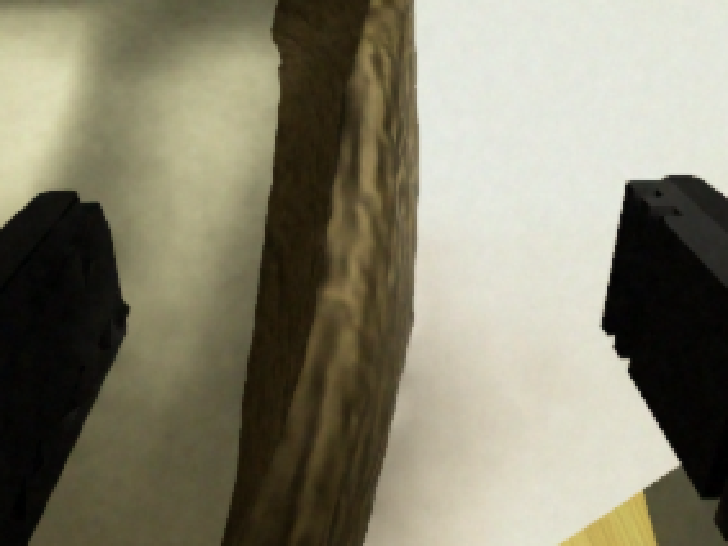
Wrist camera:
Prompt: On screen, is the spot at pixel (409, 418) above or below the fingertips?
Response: In the picture, the spot at pixel (409, 418) is below the fingertips.

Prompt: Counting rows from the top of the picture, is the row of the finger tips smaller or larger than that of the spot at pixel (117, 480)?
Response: The row number is smaller for the finger tips.

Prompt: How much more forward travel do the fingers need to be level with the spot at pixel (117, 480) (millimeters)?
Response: For the fingertips to be even with the spot at pixel (117, 480), the arm must advance 18mm.

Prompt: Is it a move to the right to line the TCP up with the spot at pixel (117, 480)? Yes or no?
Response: No.

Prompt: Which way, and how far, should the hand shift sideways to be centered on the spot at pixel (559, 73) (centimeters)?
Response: In the left-right direction, the spot at pixel (559, 73) is displaced from the claw by 5.0cm right.

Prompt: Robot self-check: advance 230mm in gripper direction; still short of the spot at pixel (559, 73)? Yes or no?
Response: No.

